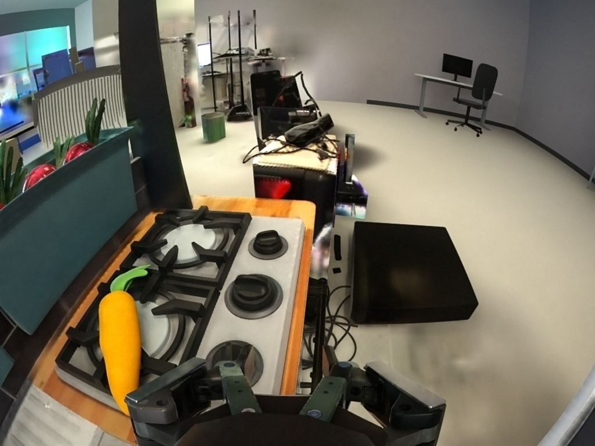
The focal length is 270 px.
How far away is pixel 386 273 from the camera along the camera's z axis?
0.968 m

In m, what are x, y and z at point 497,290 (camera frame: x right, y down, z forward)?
(0.895, 0.303, 0.972)

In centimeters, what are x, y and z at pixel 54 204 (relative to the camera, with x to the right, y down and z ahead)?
(-23.5, -1.8, 19.1)

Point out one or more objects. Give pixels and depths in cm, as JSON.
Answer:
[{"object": "red radish", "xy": [95, 132], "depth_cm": 26.4}, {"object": "stove knob", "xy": [261, 297], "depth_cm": 25.0}, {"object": "orange carrot", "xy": [117, 356], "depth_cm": 15.2}]

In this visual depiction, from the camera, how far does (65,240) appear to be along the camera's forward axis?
21.2 cm

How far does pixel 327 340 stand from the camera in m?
0.832

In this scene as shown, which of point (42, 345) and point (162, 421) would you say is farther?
point (42, 345)

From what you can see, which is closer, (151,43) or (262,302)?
(262,302)

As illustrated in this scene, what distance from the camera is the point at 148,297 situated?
237 millimetres

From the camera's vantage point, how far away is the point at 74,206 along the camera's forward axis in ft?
0.726

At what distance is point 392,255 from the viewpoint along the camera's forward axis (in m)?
1.049

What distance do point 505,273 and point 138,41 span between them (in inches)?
60.77

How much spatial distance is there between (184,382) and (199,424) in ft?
0.223

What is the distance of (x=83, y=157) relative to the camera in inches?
8.64

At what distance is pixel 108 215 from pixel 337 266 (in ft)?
3.181

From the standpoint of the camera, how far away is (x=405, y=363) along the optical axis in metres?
0.750

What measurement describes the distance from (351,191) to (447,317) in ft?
2.596

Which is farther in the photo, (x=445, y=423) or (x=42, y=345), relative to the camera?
(x=445, y=423)
